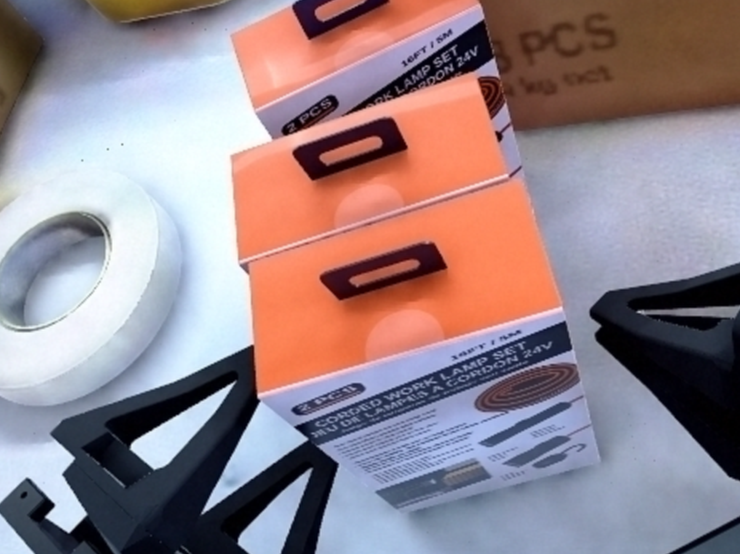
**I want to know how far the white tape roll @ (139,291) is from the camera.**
Approx. 47.9 cm

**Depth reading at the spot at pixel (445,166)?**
Approx. 27.7 cm

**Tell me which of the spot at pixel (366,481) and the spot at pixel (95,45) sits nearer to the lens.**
The spot at pixel (366,481)

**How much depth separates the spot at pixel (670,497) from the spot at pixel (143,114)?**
Approx. 25.6 cm

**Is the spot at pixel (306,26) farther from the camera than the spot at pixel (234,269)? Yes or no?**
No

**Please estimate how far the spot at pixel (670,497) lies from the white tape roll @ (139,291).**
Approx. 32.0 cm

